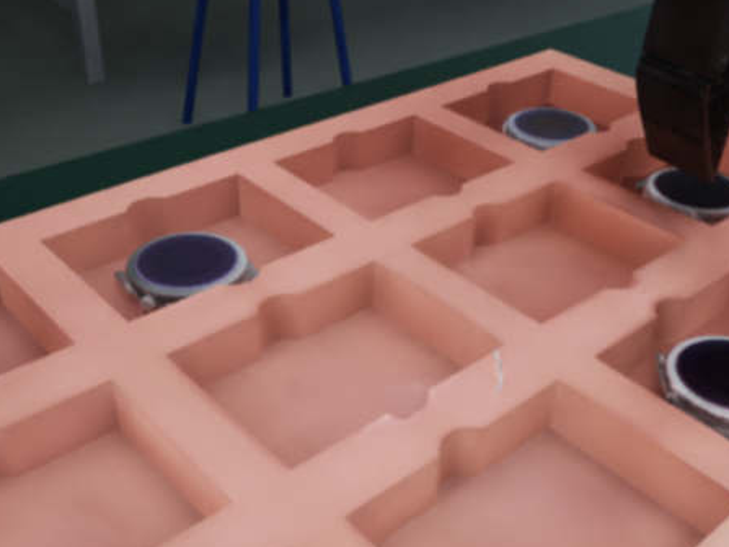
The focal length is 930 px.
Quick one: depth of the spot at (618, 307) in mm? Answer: 291 millimetres
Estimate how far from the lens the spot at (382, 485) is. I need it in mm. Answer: 225 millimetres
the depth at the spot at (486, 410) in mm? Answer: 249 millimetres
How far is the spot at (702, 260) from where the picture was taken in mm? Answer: 316 millimetres
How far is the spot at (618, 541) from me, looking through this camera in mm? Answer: 235 millimetres
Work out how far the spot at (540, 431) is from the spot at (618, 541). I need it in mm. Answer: 43 millimetres
